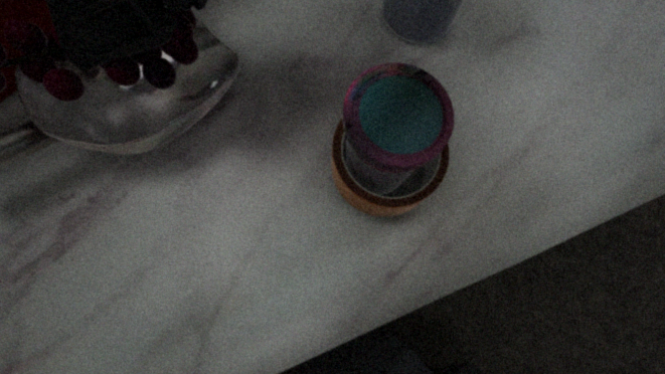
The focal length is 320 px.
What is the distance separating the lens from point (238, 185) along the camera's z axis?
0.291 metres

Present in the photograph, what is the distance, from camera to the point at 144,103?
308mm

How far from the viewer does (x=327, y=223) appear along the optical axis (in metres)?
0.282

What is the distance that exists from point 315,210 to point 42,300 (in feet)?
0.735

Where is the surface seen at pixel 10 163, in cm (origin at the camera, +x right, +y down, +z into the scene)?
(-22.6, -1.4, 25.0)

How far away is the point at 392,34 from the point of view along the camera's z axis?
13.32 inches

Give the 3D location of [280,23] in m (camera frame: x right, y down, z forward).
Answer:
(-0.048, -0.157, 0.338)

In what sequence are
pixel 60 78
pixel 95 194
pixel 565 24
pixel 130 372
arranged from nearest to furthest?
pixel 60 78
pixel 130 372
pixel 95 194
pixel 565 24

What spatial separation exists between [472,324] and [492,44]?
86.6cm

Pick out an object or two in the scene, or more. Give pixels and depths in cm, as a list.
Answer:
- orange tape roll (351, 194): 25.6 cm

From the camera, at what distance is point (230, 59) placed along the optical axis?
0.996 feet

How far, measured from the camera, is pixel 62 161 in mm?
295

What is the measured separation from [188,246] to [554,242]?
34.0 centimetres

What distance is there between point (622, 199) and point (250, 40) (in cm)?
40.4

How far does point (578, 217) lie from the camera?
29.6 cm

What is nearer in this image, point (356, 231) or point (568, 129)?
point (356, 231)

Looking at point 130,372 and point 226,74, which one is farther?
point 226,74

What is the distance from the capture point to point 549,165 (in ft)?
0.988
